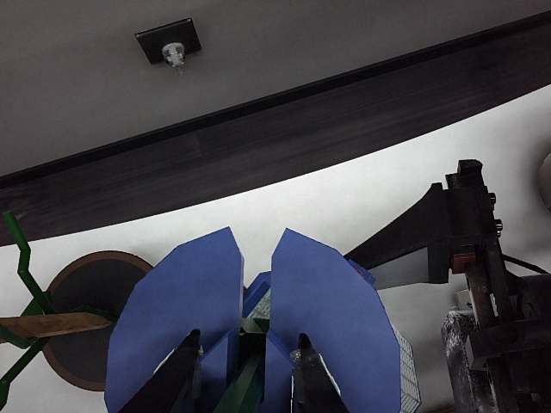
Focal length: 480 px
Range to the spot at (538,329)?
7 inches
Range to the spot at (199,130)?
42 inches
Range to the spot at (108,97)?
33 inches
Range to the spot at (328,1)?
30 inches
